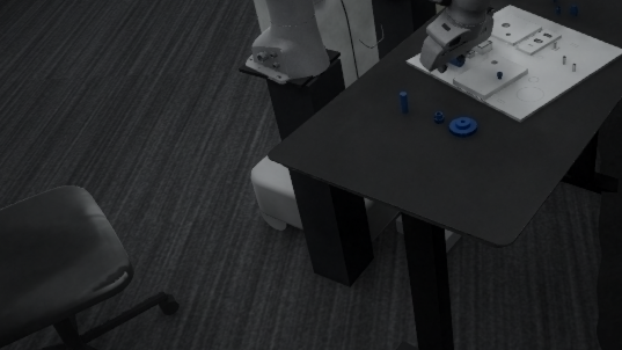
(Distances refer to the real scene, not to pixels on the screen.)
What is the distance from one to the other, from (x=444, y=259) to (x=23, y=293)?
1006 millimetres

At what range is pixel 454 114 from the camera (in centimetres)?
167.2

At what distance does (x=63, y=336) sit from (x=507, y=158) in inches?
52.89

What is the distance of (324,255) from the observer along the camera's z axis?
2299 mm

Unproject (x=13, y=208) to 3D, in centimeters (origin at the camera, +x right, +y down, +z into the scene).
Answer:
(-79.7, 9.0, 214.8)

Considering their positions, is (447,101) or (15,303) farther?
(15,303)

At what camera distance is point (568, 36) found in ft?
6.017

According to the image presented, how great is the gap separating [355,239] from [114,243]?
2.258ft

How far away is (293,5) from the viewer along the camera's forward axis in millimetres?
1781

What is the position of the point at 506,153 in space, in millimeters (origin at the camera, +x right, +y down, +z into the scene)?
(411, -45, 1533)

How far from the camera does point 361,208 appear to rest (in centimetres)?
224.9

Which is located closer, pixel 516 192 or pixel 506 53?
pixel 516 192

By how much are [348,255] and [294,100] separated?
0.564 m

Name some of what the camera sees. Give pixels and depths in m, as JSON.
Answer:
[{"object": "white task board", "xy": [520, 45], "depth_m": 1.820}, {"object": "swivel chair", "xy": [50, 265], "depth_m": 1.956}]

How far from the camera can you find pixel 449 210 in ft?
4.684

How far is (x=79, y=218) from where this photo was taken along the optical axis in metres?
2.102

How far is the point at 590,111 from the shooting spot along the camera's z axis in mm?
1594

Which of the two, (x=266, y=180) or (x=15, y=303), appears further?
(x=266, y=180)
